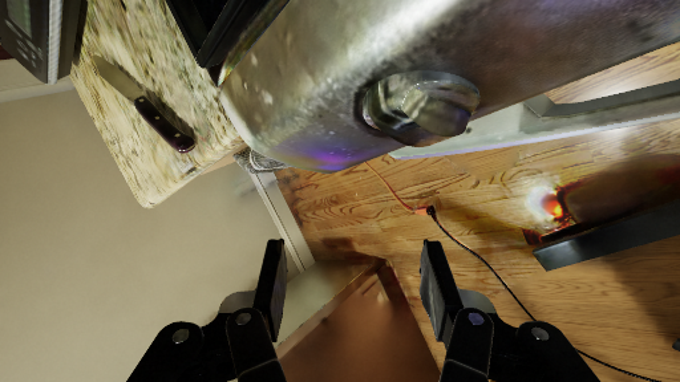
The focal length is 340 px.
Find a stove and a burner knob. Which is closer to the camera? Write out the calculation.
Stove: at (213, 48), depth ≈ 17.9 cm
Burner knob: at (450, 106), depth ≈ 14.4 cm
Comparison: 14.4 < 17.9
Closer to the camera: burner knob
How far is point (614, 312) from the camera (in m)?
1.025
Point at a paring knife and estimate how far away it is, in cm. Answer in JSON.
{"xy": [162, 124], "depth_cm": 31.0}
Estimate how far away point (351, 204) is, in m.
1.683
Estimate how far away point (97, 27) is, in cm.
36.1
